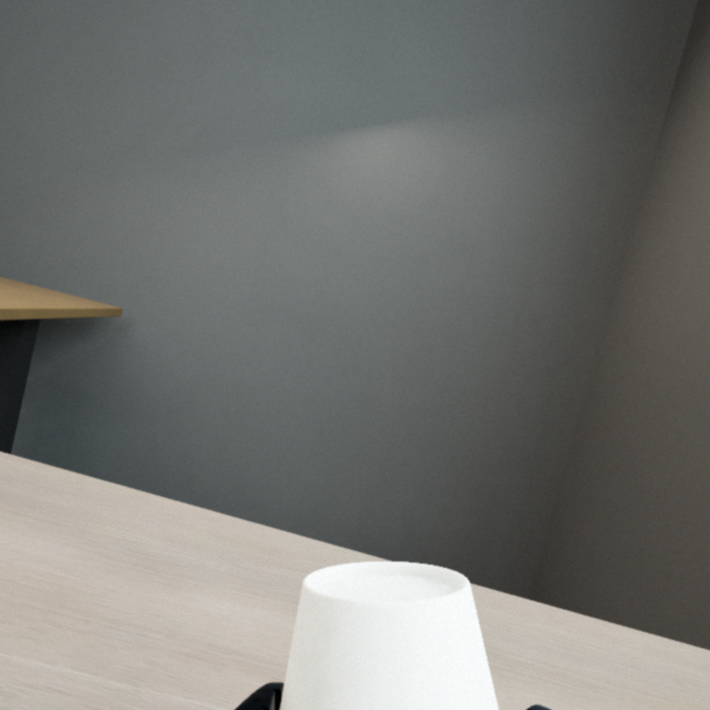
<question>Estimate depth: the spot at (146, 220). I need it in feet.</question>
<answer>Roughly 6.2 feet from the viewpoint.</answer>
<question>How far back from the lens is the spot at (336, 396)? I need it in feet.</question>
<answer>6.4 feet from the camera.</answer>
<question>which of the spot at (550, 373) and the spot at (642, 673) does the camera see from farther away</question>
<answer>It's the spot at (550, 373).</answer>
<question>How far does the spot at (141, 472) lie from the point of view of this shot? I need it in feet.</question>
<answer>Estimated at 6.5 feet.</answer>
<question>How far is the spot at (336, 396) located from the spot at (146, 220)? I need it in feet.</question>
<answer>Straight line: 2.9 feet.</answer>
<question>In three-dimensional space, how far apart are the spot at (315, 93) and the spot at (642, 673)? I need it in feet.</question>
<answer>Looks like 6.2 feet.</answer>
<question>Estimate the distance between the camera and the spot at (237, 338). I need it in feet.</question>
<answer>It's about 6.3 feet away.</answer>
